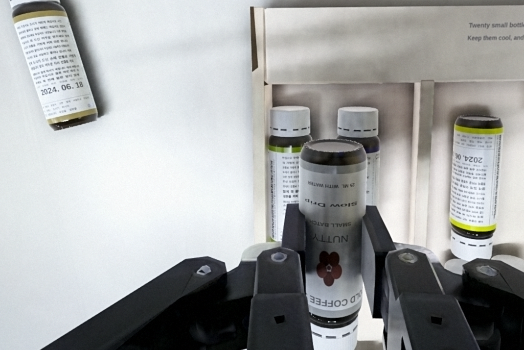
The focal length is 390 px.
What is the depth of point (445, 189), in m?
0.229
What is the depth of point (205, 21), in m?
0.215
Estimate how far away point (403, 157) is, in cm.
22.6
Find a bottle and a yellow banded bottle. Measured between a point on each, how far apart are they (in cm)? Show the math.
Bottle: at (346, 164), depth ≈ 12.7 cm
Yellow banded bottle: at (476, 154), depth ≈ 20.0 cm
Offset across the image ≈ 7.5 cm
Depth offset = 20.0 − 12.7 = 7.3 cm
Straight-line distance = √(offset across the image² + depth offset²) = √(7.5² + 7.3²) = 10.5 cm
